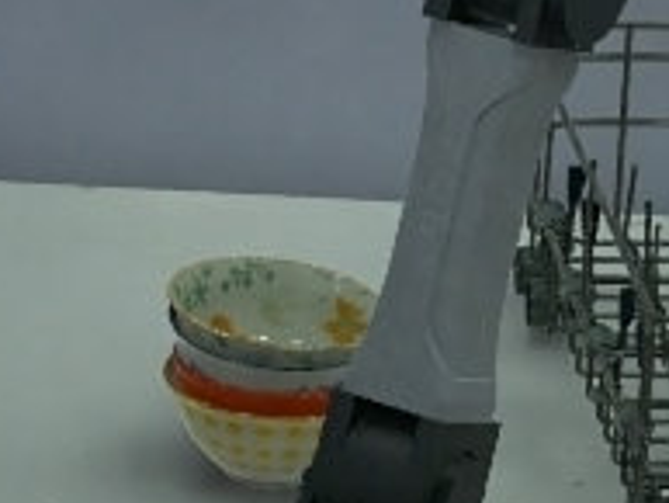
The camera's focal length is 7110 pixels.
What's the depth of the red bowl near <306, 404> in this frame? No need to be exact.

3.8 m, roughly.

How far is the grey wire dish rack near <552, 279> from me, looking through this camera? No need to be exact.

4.1 m.

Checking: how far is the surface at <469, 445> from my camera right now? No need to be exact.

It's roughly 3.6 m from the lens.

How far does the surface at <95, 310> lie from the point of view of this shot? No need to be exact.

4.1 m, roughly.

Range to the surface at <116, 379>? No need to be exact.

It's roughly 4.0 m from the lens.

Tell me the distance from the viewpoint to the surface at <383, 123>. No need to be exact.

4.3 m from the camera.

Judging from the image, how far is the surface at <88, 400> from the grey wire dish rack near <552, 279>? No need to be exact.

Close to 0.3 m.

